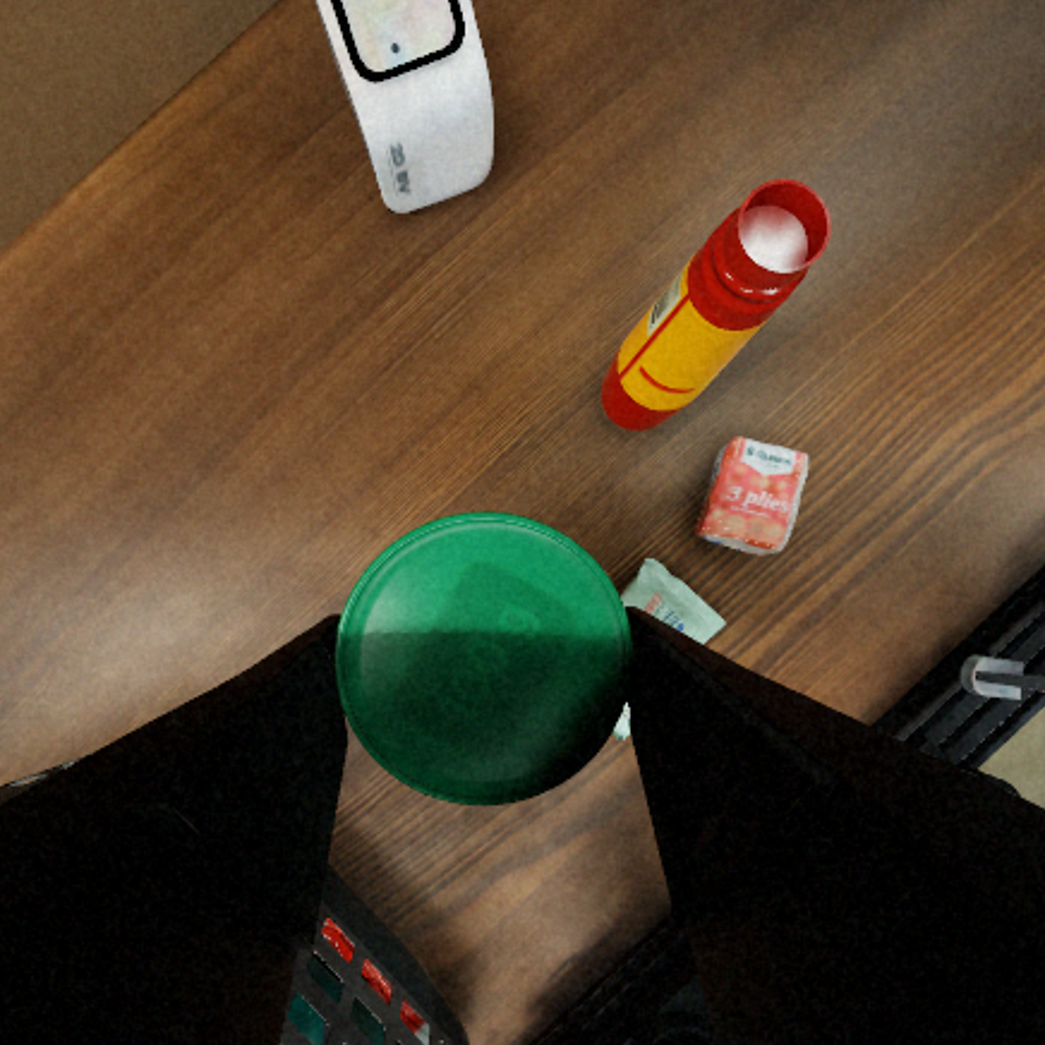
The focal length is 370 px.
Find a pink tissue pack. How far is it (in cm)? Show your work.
Location: (744, 499)
Opposite edges: (738, 548), (769, 443)
Apparent size = sqrt((769 - 738)^2 + (548 - 443)^2) = 109 px
Physical size: about 7.7 cm
Distance = focal length * physical size / apparent size = 370 * 7.7 / 109 = 26.1 cm
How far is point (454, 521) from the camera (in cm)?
8.0
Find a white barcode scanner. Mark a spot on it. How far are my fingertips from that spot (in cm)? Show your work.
Where the fingertips would meet: pixel (483, 630), depth: about 10.2 cm
White barcode scanner: pixel (408, 77), depth: about 23.4 cm
Ahead = object depth - fingertip depth = 23.4 - 10.2 = 13.2 cm
Right of the fingertips: about -4.8 cm
Down from the fingertips: about -32.4 cm
Straight-line distance = sqrt(ahead^2 + right^2 + down^2) = sqrt(13.2^2 + (-4.8)^2 + (-32.4)^2) = 35.3 cm
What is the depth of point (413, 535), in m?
0.080
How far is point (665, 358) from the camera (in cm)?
20.6
